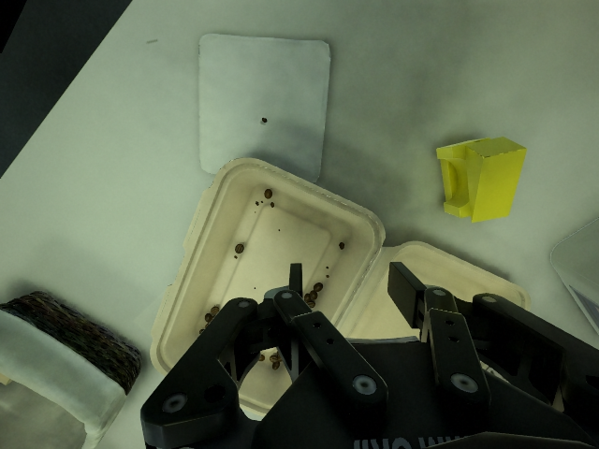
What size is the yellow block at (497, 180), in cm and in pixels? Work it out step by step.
Real size: about 6.3 cm
Edge pixels: (494, 138), (501, 216)
Apparent size = sqrt((501 - 494)^2 + (216 - 138)^2) = 78 px
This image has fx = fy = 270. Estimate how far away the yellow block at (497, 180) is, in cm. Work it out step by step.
Distance from the camera = focal length * real size / apparent size = 270 * 6.3 / 78 = 21.8 cm
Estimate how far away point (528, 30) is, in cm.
23.0
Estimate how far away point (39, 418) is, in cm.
32.1
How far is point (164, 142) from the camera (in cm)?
27.1
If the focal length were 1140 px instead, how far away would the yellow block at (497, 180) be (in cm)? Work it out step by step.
Distance from the camera = focal length * real size / apparent size = 1140 * 6.3 / 78 = 92.1 cm
